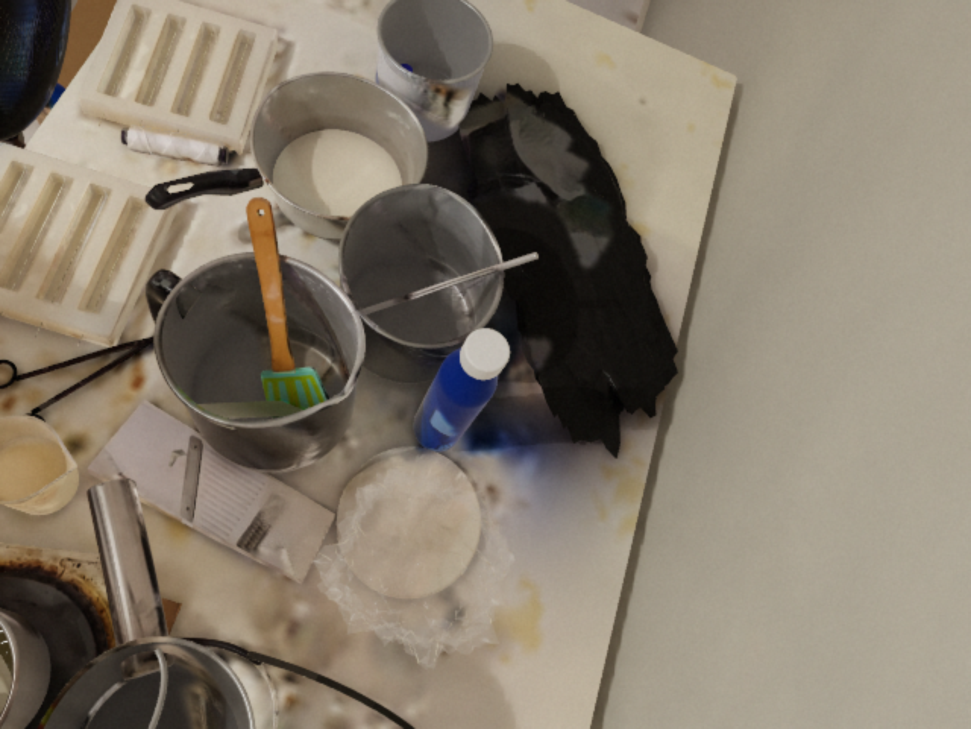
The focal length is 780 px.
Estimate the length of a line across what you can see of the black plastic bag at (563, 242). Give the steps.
Actual size ≈ 44.4 cm
Endpoints: (508, 83), (622, 411)
Size in pixels = √((622 − 508)² + (411 − 83)²) = 347 px
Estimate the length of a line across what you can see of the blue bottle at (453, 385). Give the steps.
Actual size ≈ 5.2 cm
Endpoints: (435, 376), (486, 403)
Size in pixels = √((486 − 435)² + (403 − 376)²) = 58 px
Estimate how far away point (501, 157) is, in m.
0.949
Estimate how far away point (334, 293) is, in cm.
71.5
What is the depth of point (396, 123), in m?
0.890
